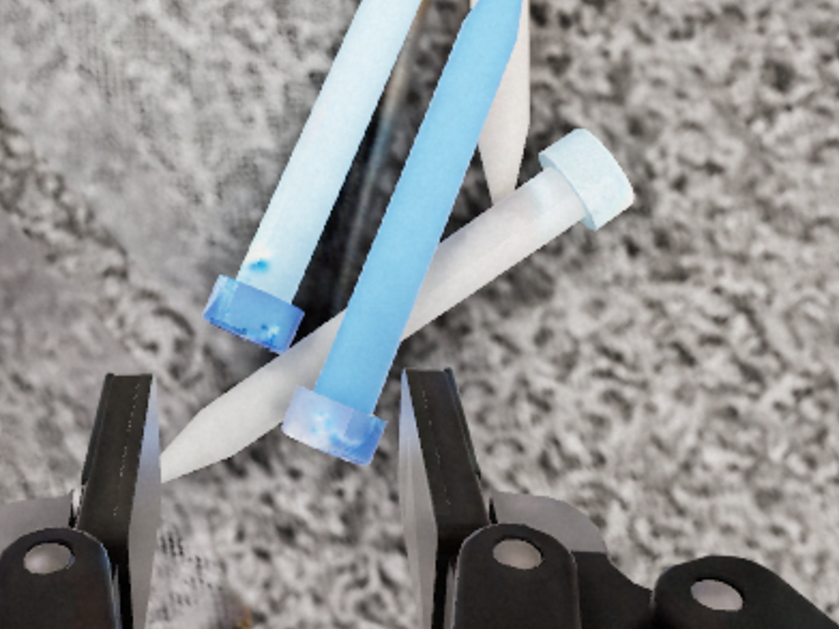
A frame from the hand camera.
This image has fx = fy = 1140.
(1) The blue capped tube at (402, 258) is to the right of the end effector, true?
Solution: yes
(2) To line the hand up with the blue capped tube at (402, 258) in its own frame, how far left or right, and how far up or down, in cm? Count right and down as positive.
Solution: 2.8, 1.5
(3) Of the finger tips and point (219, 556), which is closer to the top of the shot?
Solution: the finger tips
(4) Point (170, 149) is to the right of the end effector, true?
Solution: no
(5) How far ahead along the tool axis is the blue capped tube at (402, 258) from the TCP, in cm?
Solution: 9.2
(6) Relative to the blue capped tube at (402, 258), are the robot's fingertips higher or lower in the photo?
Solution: lower
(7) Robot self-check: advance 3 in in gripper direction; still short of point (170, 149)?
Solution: yes
